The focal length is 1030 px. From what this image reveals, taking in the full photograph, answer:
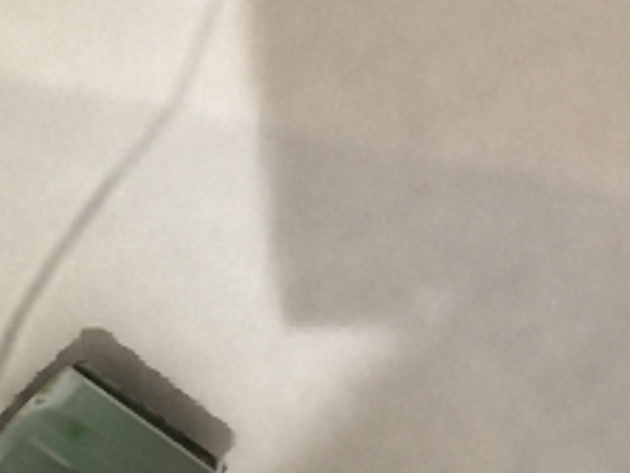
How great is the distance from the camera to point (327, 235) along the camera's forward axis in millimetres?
173

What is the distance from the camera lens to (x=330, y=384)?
0.594 feet

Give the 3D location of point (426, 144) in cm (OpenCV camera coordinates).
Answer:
(1.8, -1.5, 16.7)

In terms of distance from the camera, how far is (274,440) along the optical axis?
184 mm

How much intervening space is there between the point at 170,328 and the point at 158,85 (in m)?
0.040

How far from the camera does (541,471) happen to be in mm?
187

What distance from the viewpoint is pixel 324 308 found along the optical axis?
0.177 metres

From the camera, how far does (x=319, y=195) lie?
0.560 ft

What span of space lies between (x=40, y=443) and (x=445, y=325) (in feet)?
0.227

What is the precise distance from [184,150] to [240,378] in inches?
1.59

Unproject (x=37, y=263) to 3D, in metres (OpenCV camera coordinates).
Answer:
(-0.044, 0.005, 0.174)

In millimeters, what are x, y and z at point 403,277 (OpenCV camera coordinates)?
(15, 7, 175)

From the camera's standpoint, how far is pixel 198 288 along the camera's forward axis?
176 mm

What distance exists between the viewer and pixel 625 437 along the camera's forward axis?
185mm

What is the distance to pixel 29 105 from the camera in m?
0.166
